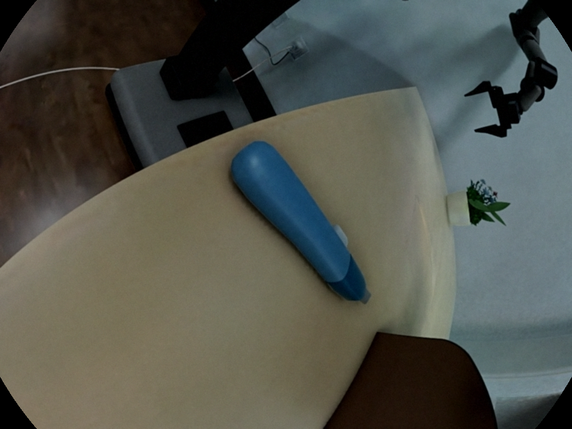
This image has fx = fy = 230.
Which has the lower depth value, the potted plant at (473, 211) or the spot at pixel (205, 89)?
Answer:
Between the potted plant at (473, 211) and the spot at pixel (205, 89), the one more in the foreground is the potted plant at (473, 211).
Between the spot at pixel (285, 165) and the spot at pixel (118, 103), which is further from where the shot was taken?
Answer:
Between the spot at pixel (118, 103) and the spot at pixel (285, 165), the one lying at greater depth is the spot at pixel (118, 103).
Tell me the distance between the camera and the spot at pixel (309, 254). (in meters) Roughly is fine.
Answer:
The depth of the spot at pixel (309, 254) is 0.09m.
Which is closer: the spot at pixel (396, 365), the spot at pixel (275, 4)?
Answer:
From the camera's viewpoint, the closer of the spot at pixel (396, 365) and the spot at pixel (275, 4) is the spot at pixel (396, 365).
Q: distance between the spot at pixel (275, 4) and the potted plant at (473, 211) in meters? Roughly is fine.
Answer:
The spot at pixel (275, 4) and the potted plant at (473, 211) sit about 0.78m from each other.
Estimate the distance that separates the spot at pixel (205, 89) and the spot at pixel (396, 365). (in meters) Roughly is fine.
Answer:
The segment joining the spot at pixel (205, 89) and the spot at pixel (396, 365) has a length of 0.83m.
Using depth, how far is the spot at pixel (118, 103) from the spot at pixel (198, 47) in meters? Roughly is fine.
Answer:
From the spot at pixel (118, 103) to the spot at pixel (198, 47) it is 0.30m.
